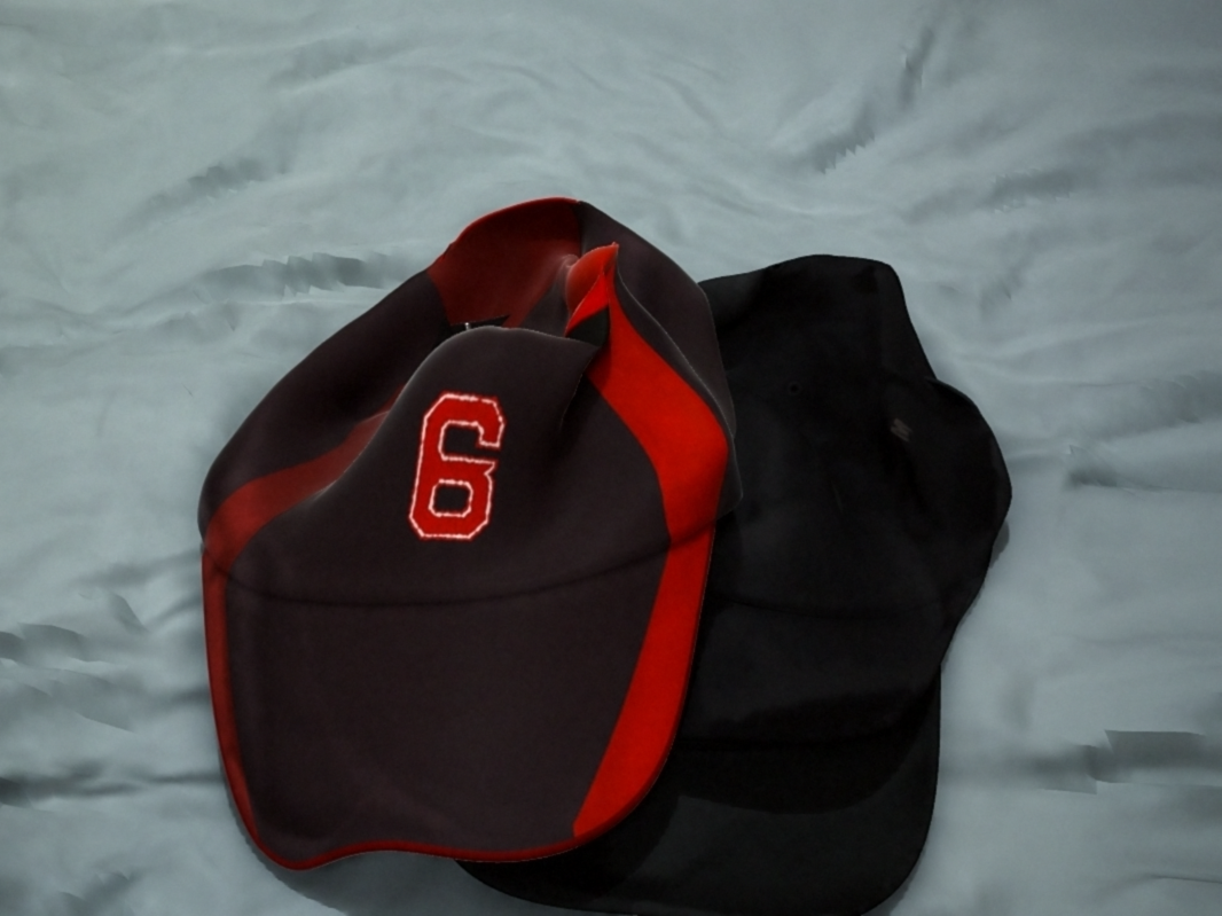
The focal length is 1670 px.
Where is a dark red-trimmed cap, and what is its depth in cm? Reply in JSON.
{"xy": [446, 642], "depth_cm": 53.2}
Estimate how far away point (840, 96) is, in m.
0.844
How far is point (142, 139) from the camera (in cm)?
83.1
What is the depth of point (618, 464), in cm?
55.7
